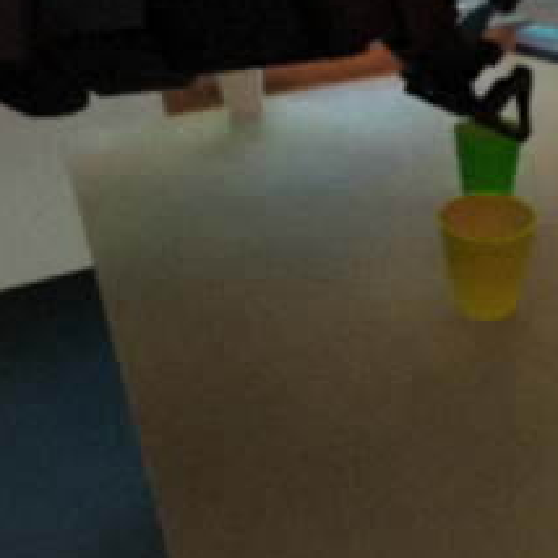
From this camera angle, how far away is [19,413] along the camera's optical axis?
156.9 cm

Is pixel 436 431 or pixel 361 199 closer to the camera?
pixel 436 431

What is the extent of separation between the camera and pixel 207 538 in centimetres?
32.2

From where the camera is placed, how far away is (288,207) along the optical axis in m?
0.628

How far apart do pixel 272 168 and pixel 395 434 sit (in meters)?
0.465

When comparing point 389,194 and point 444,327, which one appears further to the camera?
point 389,194

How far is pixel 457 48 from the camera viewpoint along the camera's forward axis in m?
0.438

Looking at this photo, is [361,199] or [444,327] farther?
[361,199]

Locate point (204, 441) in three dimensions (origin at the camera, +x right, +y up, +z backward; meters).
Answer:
(-0.038, -0.098, -0.376)

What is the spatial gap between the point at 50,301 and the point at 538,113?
64.64 inches

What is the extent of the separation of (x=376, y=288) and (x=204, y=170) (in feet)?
1.204

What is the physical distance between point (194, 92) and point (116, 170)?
0.274 m

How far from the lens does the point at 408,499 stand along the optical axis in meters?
0.306

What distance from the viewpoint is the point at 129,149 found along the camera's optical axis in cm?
86.1

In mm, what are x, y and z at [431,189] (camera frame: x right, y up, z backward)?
(182, 107, -610)

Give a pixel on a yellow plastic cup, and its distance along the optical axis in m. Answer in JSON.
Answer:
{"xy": [481, 275], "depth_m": 0.373}

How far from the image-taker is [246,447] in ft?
1.195

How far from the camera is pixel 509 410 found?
33.4cm
